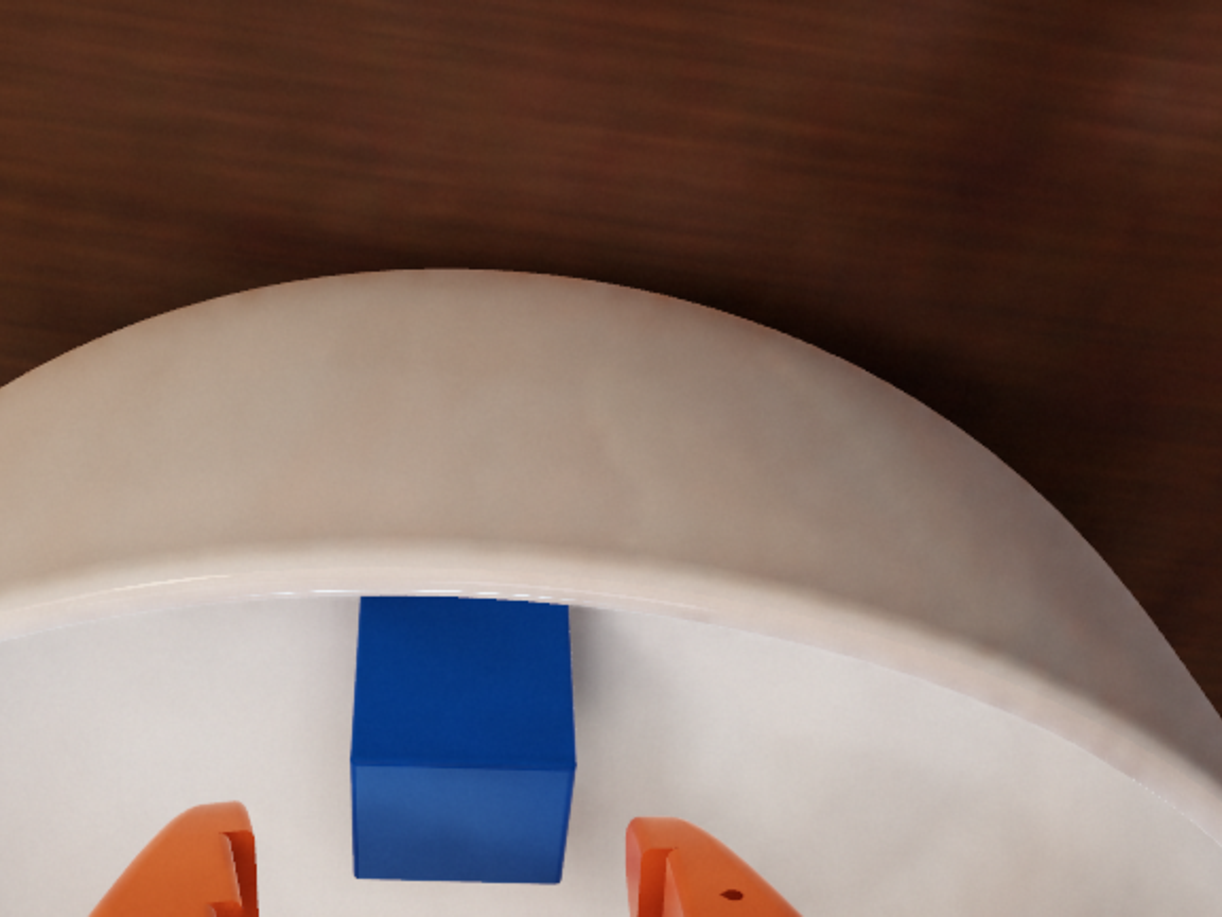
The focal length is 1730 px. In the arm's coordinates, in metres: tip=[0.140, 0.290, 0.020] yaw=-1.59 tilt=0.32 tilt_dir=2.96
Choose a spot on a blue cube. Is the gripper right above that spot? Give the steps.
Blue cube: at (478, 688)
Where the gripper would land: (437, 798)
Gap right in the image: about 0.003 m
Gap up in the image: about 0.005 m
Image right, in the arm's axes = (cos(yaw), sin(yaw)) = (cos(-1.59), sin(-1.59)) = (-0.019, -1.000)
Image up, in the arm's axes = (-sin(yaw), cos(yaw)) = (1.000, -0.019)
Move = gap right * image right + gap up * image up = 0.003 * (-0.019, -1.000) + 0.005 * (1.000, -0.019) = (0.005, -0.003) m
Target = tip + move = (0.140, 0.290) + (0.005, -0.003) = (0.145, 0.287) m
Length of the move = sqrt(0.005^2 + (-0.003)^2) = 0.006 m
Lined up (within 0.02 m)? 0.006 < 0.02, so yes
